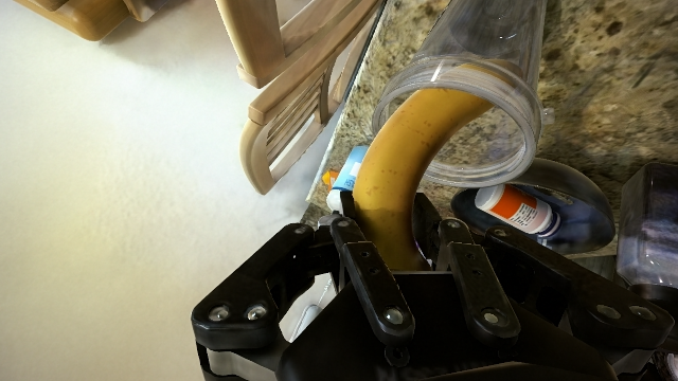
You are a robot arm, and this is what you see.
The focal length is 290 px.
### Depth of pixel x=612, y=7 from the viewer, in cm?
21.8 centimetres

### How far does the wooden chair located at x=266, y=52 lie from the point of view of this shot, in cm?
35.8 centimetres

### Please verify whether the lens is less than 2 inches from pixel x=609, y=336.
No

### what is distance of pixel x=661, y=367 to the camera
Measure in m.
0.645 metres

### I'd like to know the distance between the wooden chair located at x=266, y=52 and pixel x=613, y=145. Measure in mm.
404 millimetres

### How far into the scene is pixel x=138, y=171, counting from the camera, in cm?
87.6 centimetres

